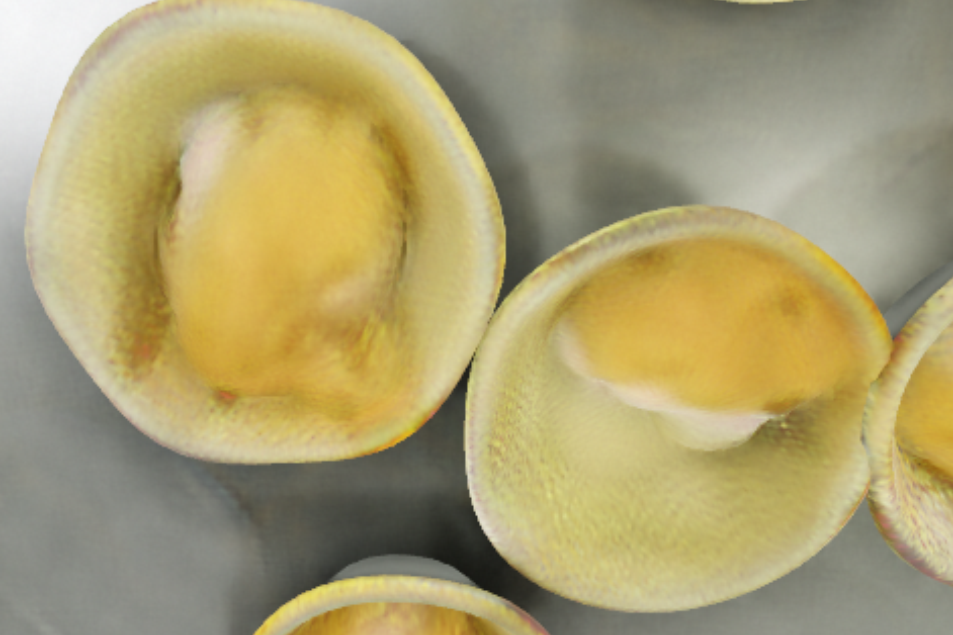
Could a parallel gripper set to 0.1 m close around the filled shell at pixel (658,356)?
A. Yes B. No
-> A.
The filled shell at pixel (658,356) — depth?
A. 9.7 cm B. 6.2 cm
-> A.
